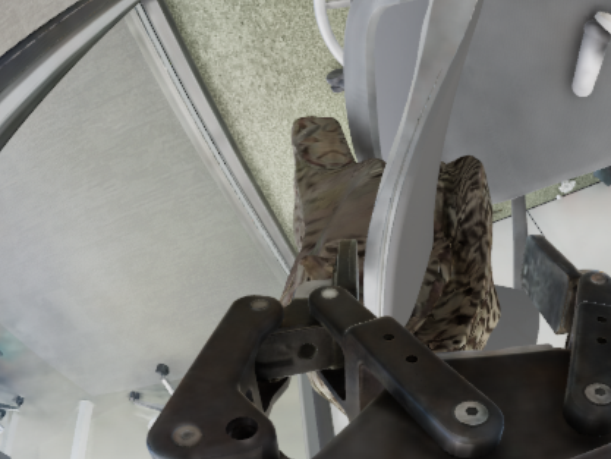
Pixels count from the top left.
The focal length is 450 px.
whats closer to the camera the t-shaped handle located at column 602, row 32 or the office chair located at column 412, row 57 the office chair
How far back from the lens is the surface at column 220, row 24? 46.1 in
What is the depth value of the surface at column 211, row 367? 3.7 in
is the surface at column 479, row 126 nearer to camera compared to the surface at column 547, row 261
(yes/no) no
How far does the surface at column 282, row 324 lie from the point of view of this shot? 4.6 in
